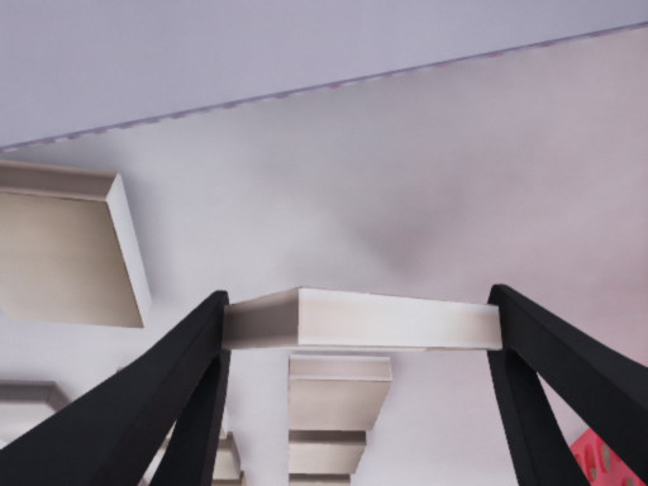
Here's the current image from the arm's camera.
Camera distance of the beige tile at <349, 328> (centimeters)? About 7.9 centimeters.
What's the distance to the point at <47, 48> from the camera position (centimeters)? About 3.3 centimeters.
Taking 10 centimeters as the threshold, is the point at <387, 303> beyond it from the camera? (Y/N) N.
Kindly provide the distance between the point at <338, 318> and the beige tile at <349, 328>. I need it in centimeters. About 0.3 centimeters.
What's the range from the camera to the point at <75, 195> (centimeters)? About 9.4 centimeters.
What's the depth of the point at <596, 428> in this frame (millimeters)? About 68 millimeters.
